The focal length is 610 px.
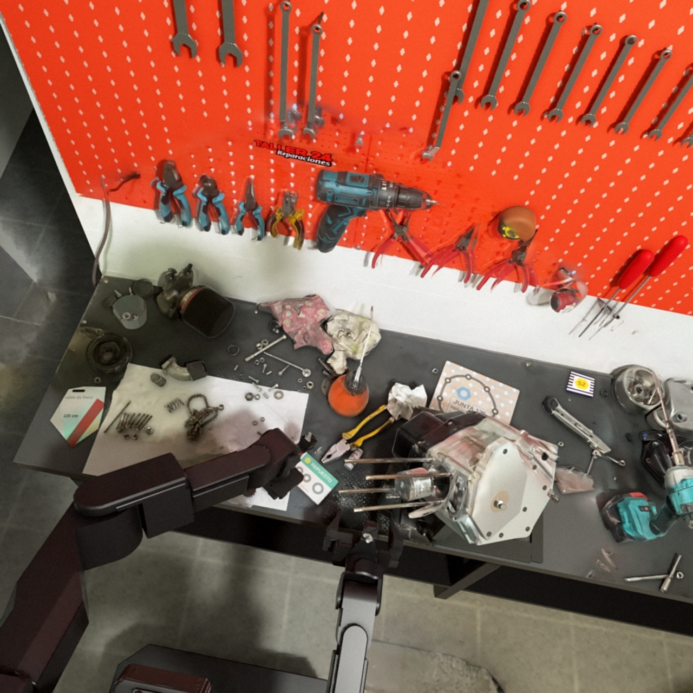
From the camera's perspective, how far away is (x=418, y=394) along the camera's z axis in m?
1.384

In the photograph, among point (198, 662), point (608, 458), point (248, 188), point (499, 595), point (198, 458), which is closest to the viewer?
point (248, 188)

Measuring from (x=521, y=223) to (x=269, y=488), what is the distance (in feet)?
2.238

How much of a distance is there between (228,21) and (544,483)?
2.931 ft

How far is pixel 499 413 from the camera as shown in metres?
1.440

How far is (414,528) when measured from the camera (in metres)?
1.274

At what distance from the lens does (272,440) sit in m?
1.109

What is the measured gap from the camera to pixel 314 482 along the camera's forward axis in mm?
1305

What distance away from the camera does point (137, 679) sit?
61.5 cm

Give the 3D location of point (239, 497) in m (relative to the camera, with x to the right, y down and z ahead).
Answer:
(-0.224, 0.316, 1.280)

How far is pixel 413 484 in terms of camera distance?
0.969 m

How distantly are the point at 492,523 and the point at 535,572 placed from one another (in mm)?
998

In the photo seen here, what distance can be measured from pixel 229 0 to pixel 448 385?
93.8 cm

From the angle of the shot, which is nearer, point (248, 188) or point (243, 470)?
point (243, 470)

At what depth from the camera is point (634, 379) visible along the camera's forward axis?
150.9cm

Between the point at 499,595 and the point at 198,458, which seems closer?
the point at 198,458

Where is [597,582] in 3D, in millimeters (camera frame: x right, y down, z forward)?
(534, 502, 1295)

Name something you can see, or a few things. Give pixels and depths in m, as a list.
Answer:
- blue cordless drill (352, 198): 1.059 m
- engine crankcase (504, 460): 0.969 m
- timing chain (190, 435): 1.325 m
- teal impact wrench (633, 515): 1.265 m
- red pliers (521, 250): 1.154 m
